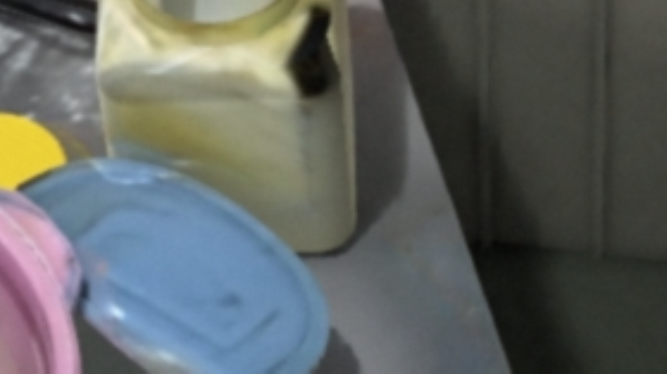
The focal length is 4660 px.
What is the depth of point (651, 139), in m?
3.68
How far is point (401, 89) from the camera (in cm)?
298.1
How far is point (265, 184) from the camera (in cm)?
283.0
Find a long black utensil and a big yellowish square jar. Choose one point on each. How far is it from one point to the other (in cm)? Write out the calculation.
Long black utensil: at (22, 1), depth ~ 300.1 cm
Big yellowish square jar: at (229, 79), depth ~ 275.1 cm
Difference across the image ~ 13.5 cm
Depth difference = 300.1 - 275.1 = 25.0 cm
Distance = sqrt(difference across the image**2 + depth difference**2) = sqrt(13.5**2 + 25.0**2) = 28.4 cm
